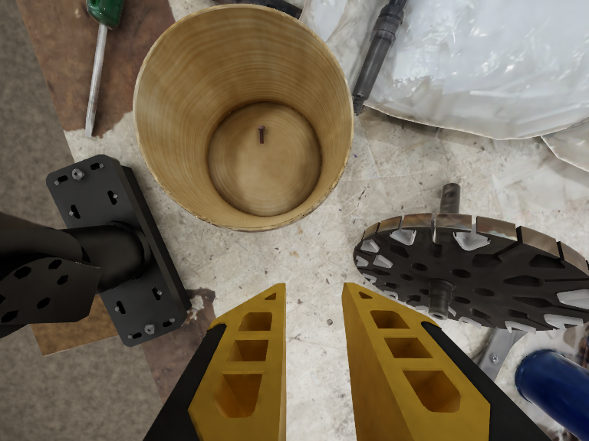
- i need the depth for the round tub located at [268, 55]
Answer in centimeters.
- 15.8 centimeters
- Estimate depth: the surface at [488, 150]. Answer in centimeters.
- 24.2 centimeters
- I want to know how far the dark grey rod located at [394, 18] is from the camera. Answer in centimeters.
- 15.8 centimeters
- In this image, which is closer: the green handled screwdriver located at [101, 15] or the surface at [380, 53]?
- The surface at [380, 53]
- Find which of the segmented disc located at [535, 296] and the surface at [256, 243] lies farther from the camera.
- The surface at [256, 243]
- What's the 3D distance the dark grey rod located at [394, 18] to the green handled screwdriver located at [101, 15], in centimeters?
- 28.4 centimeters
